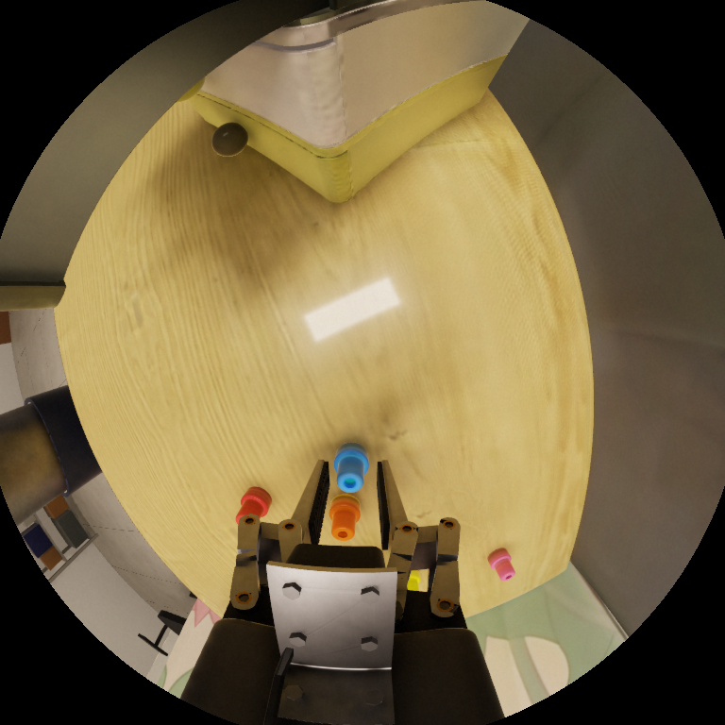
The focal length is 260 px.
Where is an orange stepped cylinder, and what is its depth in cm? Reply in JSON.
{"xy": [348, 516], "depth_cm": 18.2}
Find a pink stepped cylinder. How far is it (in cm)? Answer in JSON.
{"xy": [497, 563], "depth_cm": 20.7}
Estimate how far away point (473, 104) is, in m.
0.145
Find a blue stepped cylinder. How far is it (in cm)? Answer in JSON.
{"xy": [345, 464], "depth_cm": 17.1}
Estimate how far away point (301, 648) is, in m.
0.034
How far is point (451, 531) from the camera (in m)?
0.094
